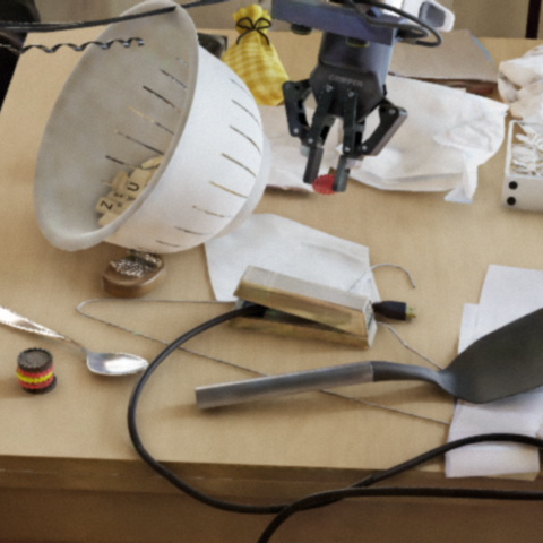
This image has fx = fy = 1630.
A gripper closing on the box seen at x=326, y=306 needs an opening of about 0.05 meters.
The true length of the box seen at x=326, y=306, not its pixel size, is 0.14 meters.
